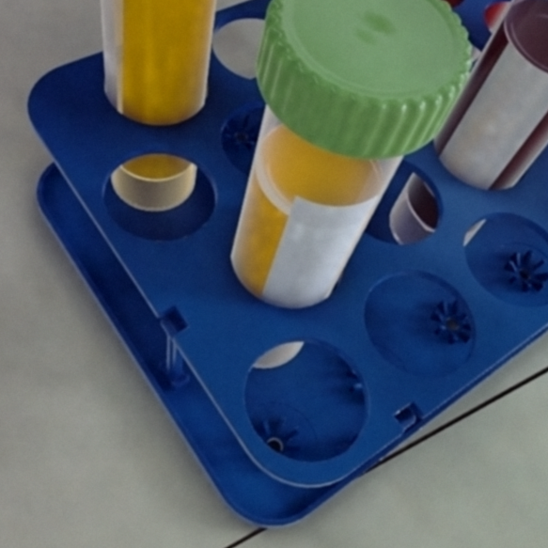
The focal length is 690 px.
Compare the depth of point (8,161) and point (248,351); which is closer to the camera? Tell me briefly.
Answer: Point (8,161) and point (248,351) differ in depth, and the closer of them is point (248,351).
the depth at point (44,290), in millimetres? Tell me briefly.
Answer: Point (44,290) has a depth from the camera of 207 mm.
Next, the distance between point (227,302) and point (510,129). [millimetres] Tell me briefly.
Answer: As the crow flies, point (227,302) to point (510,129) is 83 mm.
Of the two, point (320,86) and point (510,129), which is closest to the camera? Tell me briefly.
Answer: Measured from the camera, the closer of point (320,86) and point (510,129) is point (320,86).
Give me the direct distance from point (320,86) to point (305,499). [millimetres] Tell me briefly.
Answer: The direct distance between point (320,86) and point (305,499) works out to 125 mm.
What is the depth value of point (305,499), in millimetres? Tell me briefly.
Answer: The range from the camera to point (305,499) is 189 mm.
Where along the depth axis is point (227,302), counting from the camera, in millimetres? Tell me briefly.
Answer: Measured from the camera, point (227,302) is 164 mm away.
